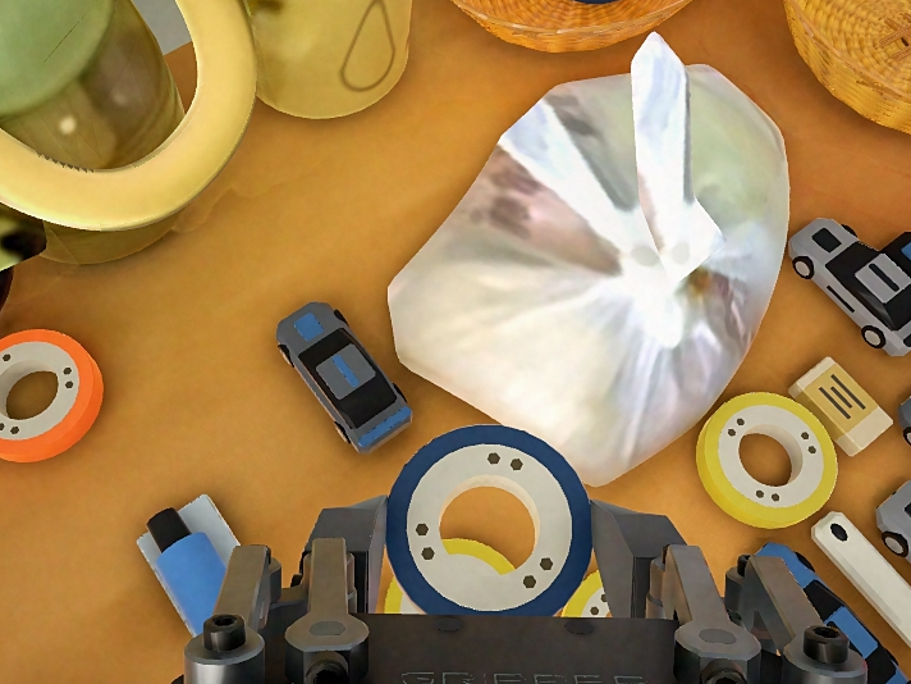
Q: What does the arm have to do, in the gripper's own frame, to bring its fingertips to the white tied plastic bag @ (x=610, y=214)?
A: right: 5.1 cm / up: 7.7 cm / forward: 11.8 cm
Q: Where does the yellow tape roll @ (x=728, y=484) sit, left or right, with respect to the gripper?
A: right
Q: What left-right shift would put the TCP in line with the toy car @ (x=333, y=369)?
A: left: 5.6 cm
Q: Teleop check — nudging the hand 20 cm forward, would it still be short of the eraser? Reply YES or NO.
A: NO
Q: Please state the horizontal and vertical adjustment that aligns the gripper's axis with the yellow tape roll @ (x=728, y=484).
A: right: 9.7 cm / down: 2.6 cm
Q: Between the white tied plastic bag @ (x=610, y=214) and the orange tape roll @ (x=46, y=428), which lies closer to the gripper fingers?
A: the white tied plastic bag
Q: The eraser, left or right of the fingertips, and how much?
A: right: 14.9 cm
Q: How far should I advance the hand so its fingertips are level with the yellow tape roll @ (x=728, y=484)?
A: 11.0 cm
